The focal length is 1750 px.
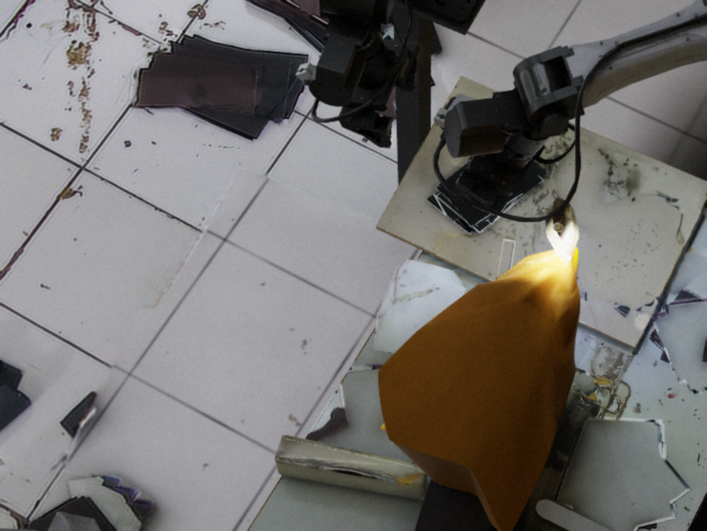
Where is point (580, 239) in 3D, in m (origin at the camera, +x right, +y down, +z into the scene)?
(0.303, -0.035, 2.340)

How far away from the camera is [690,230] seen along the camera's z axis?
92.19 inches

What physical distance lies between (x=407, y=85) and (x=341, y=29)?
0.226 metres

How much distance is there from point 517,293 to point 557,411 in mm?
154

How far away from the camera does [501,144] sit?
6.839 feet

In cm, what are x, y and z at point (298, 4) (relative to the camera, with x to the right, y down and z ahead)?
(-10.5, -50.0, 336.0)

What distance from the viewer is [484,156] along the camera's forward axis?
7.158 ft

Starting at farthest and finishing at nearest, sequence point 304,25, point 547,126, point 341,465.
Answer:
point 304,25 → point 341,465 → point 547,126

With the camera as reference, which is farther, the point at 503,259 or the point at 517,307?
the point at 503,259

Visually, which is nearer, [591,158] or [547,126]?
[547,126]

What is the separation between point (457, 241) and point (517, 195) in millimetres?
105

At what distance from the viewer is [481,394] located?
2.041m

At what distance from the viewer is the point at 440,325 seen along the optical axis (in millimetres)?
2078

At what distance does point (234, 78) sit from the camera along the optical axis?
3307 millimetres

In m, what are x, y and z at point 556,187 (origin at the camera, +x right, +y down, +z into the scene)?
(0.275, -0.105, 2.376)

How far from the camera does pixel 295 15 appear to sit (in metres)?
3.368

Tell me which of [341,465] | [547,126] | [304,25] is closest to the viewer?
[547,126]

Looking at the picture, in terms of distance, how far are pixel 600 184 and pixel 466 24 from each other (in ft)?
1.030

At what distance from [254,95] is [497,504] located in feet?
4.676

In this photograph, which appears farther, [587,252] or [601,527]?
[587,252]

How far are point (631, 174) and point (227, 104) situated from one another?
1102 mm

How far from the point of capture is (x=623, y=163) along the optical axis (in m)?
2.391

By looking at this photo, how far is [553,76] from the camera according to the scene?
2.026 meters
